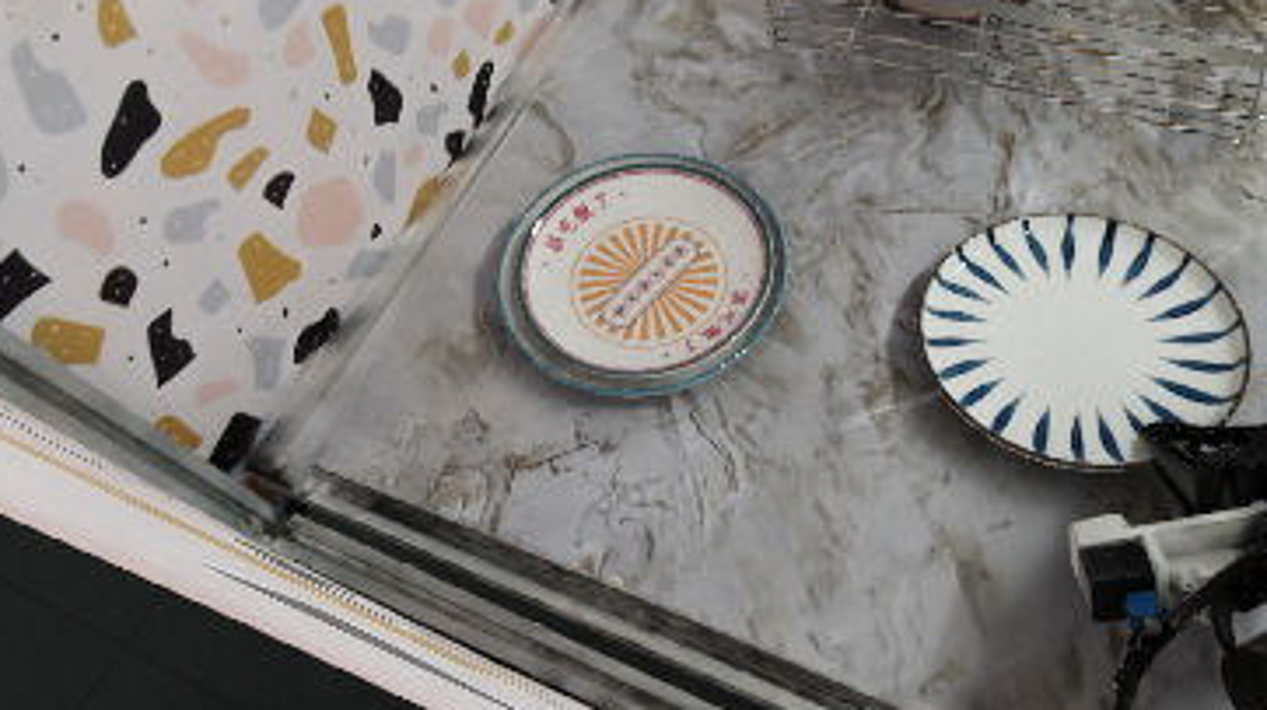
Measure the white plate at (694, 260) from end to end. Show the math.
Physical span: about 18.2 cm
Endpoints: (515, 269), (773, 269)
Apparent span = 773 - 515 = 258 px
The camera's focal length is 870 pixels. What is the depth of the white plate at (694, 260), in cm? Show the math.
Distance = focal length * physical span / apparent span = 870 * 18.2 / 258 = 61.4 cm
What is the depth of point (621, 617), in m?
0.553
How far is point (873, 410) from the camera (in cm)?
57.4
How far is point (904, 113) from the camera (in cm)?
68.2
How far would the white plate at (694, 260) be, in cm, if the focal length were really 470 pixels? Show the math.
Distance = focal length * physical span / apparent span = 470 * 18.2 / 258 = 33.2 cm
